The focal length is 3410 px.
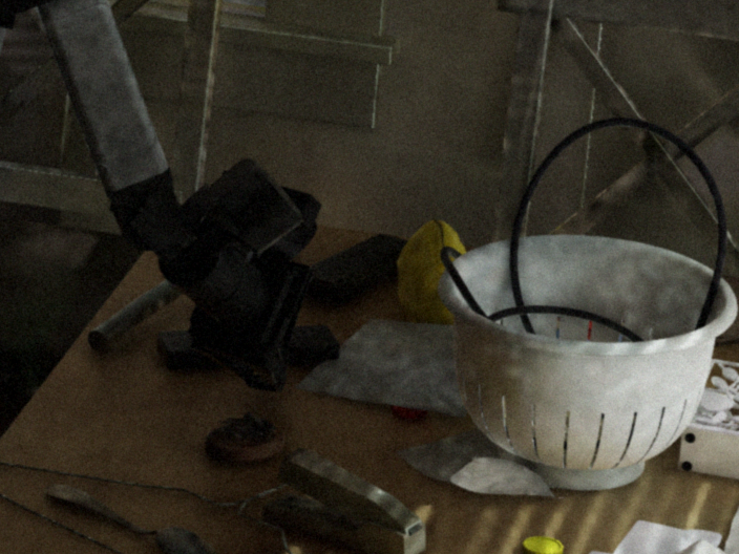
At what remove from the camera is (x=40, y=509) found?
9.172ft

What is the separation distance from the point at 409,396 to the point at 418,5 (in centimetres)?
122.5

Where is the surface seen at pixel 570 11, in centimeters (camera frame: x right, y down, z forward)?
(22.9, -30.4, 389.1)

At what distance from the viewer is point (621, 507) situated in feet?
9.47

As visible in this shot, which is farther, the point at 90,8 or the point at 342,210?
the point at 342,210

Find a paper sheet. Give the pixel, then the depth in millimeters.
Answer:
(408, 349), 3127 millimeters

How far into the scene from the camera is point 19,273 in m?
3.93

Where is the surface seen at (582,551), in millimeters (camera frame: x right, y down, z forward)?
(174, 225, 2800)

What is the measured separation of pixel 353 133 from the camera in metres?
4.26

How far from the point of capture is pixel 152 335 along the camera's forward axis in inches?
124.23

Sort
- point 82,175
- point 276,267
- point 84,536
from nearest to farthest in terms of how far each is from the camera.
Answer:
point 84,536 < point 276,267 < point 82,175

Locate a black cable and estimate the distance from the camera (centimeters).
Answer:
(567, 312), 299.5 centimeters

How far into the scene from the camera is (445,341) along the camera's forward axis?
312.5 centimetres

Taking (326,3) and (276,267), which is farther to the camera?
(326,3)

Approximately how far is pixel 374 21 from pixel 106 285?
20.40 inches

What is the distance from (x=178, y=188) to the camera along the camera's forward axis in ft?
13.44

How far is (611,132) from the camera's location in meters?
4.20

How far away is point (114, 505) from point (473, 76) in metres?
1.50

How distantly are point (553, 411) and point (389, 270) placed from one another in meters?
0.53
